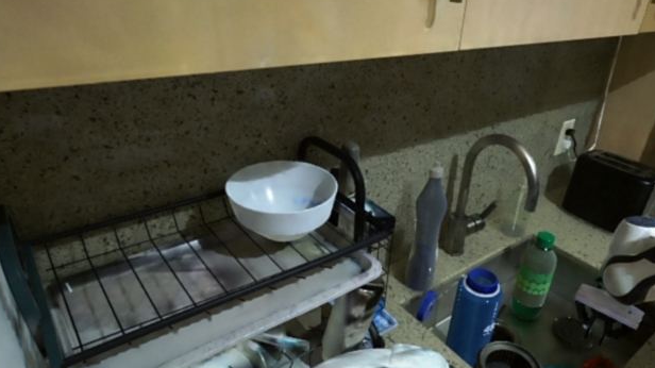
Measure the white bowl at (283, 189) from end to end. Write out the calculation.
True span ≈ 14.0 cm
Edges: (229, 201), (333, 201)
Span in pixels = 333 - 229 = 104 px
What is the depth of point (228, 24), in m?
0.302
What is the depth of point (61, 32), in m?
0.246
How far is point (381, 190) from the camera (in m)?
0.947
